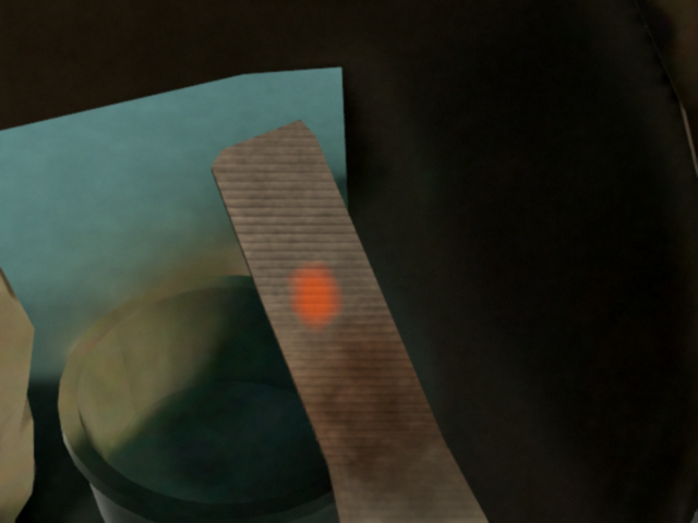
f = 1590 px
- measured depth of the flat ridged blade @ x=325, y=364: 34 cm
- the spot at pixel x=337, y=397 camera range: 34 cm
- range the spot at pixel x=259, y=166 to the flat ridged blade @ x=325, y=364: 7 cm
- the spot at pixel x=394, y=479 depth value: 32 cm
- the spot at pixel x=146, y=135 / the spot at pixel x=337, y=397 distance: 15 cm
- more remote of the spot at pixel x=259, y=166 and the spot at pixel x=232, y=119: the spot at pixel x=232, y=119
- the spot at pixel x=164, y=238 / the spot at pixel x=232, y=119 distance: 6 cm
